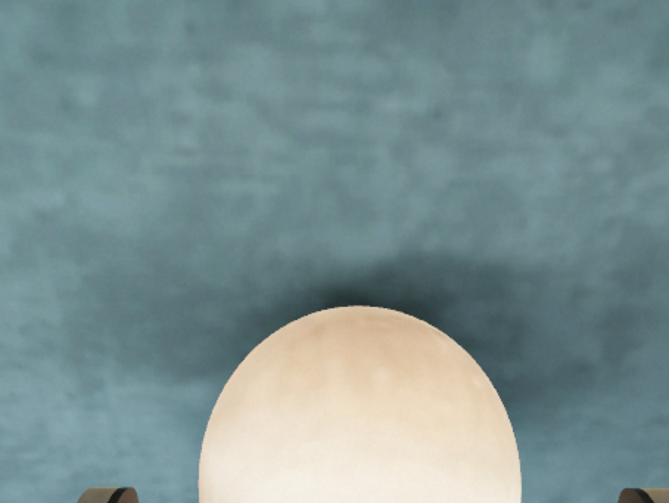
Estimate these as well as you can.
How far into the scene is the point at (314, 453), counting from the camera?
Options: 3.7cm | 7.1cm

7.1cm

please estimate depth for the point at (392, 502)
Options: 6.7cm | 1.0cm | 3.6cm | 1.9cm

6.7cm

What's the depth to the point at (441, 455)?
Options: 3.1cm | 4.7cm | 7.1cm

7.1cm

distance camera the point at (513, 453)
Options: 8.3cm | 5.4cm

8.3cm

Estimate, in the real 3D scene, the distance from the point at (314, 453) to the point at (513, 453).
Options: 25.0cm | 3.8cm | 13.3cm | 7.1cm

3.8cm

Tell me how far into the scene the point at (239, 384) sits, measured from the camera.
Options: 12.8cm | 4.0cm | 8.7cm | 5.9cm

8.7cm

